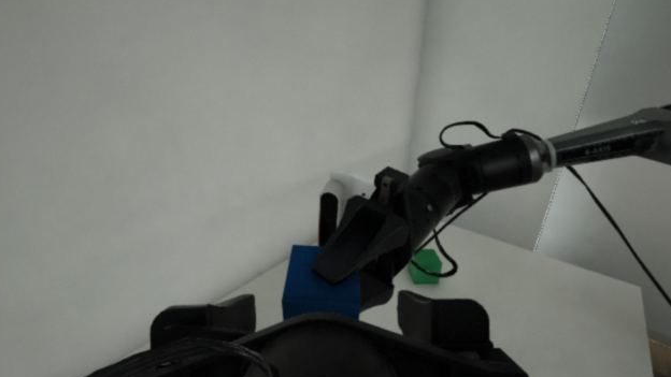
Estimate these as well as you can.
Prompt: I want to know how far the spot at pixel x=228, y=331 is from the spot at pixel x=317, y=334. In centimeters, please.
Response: About 4.3 centimeters.

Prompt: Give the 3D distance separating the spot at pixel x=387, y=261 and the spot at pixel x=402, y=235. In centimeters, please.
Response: It's about 4.7 centimeters.

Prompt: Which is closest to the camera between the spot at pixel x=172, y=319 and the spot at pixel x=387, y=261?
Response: The spot at pixel x=172, y=319, by the look of it.

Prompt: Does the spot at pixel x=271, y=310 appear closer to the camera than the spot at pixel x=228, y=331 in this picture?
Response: no

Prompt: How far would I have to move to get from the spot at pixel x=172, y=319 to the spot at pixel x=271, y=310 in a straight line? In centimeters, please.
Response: Best guess: 44.9 centimeters.

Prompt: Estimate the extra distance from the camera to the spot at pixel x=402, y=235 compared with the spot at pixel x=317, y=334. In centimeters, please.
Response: That's about 13.3 centimeters.

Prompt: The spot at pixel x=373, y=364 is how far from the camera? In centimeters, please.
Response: It's about 9.3 centimeters away.

